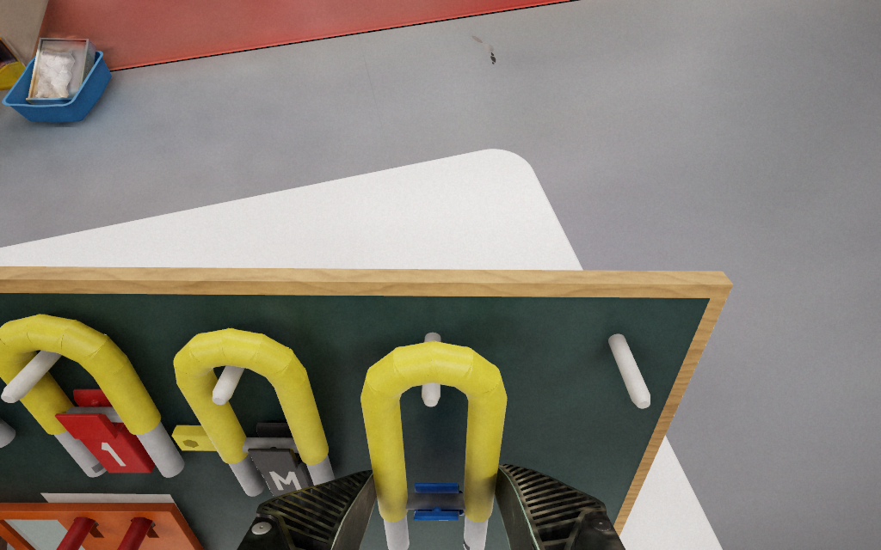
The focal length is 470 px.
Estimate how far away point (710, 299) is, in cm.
16.4
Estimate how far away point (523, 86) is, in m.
1.746
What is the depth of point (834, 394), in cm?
115.1
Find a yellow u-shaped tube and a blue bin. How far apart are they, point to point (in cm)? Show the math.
Yellow u-shaped tube: pixel (482, 418), depth ≈ 14.7 cm
Blue bin: pixel (70, 112), depth ≈ 160.2 cm
Offset across the image ≈ 139.6 cm
Depth offset = 160.2 - 14.7 = 145.5 cm
Distance = √(offset across the image² + depth offset²) = √(139.6² + 145.5²) = 201.6 cm
